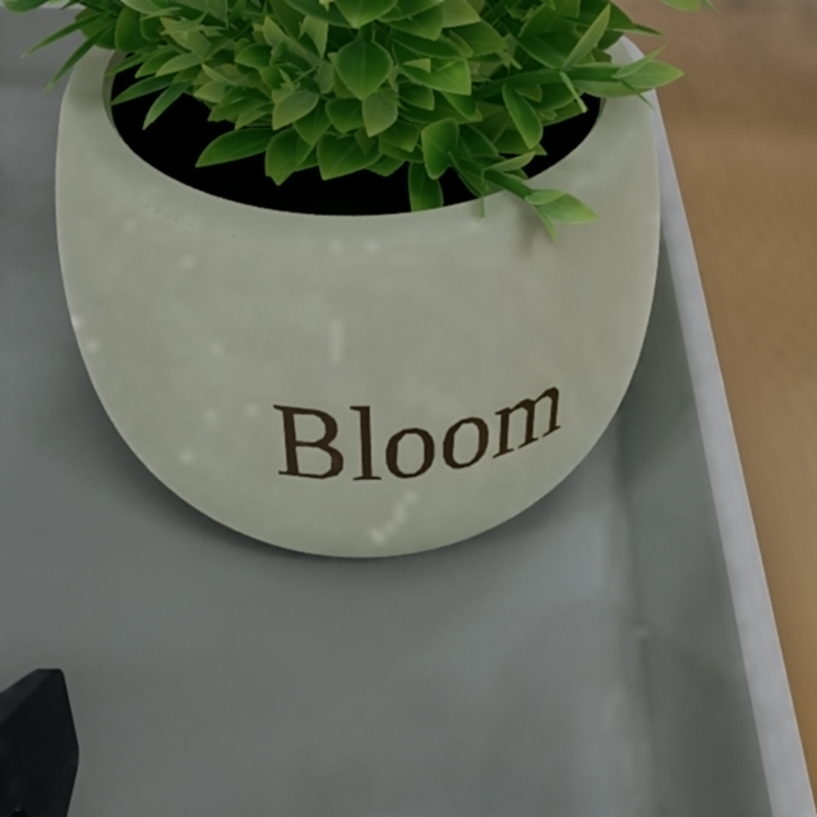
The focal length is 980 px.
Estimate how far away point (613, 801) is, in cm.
16.6
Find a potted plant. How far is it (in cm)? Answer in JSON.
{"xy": [232, 240], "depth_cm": 14.3}
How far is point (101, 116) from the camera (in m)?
0.163
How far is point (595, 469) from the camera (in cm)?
21.5
